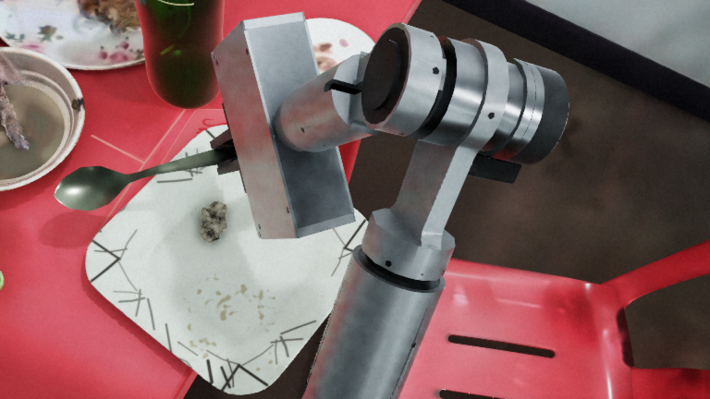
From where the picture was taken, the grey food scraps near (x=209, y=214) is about 670 mm away.
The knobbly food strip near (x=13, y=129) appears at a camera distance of 663 mm.
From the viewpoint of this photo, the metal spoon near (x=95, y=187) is 588 mm away.
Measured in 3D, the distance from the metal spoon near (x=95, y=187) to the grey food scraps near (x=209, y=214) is 116 mm.
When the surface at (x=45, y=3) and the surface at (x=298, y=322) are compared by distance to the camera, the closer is the surface at (x=298, y=322).
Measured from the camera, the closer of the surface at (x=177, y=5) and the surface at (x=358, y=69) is the surface at (x=358, y=69).
